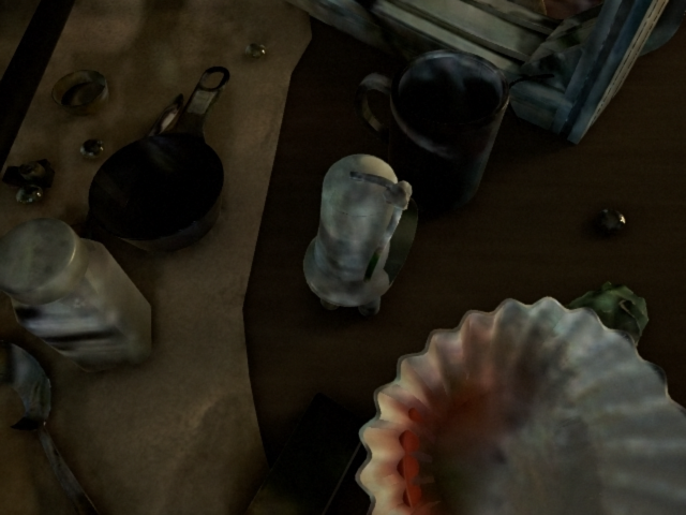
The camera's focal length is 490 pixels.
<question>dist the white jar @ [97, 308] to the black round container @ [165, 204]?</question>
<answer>13.7 cm.</answer>
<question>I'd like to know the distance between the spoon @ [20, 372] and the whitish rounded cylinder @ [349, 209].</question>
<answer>23.5 cm.</answer>
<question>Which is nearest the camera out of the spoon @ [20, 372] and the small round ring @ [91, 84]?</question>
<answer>The spoon.</answer>
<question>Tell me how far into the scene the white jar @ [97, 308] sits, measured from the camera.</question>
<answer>24.7 cm.</answer>
